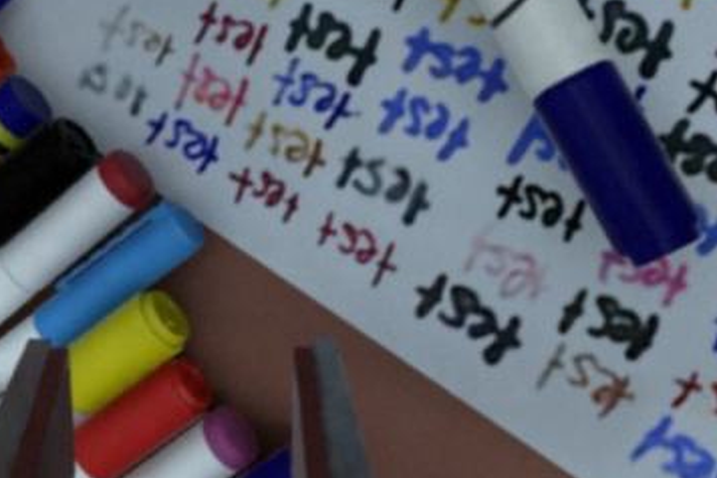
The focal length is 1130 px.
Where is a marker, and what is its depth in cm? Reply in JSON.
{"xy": [667, 216], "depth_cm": 19.2}
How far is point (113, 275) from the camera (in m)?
0.271
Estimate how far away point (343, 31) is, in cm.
26.1
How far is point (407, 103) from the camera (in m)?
0.255
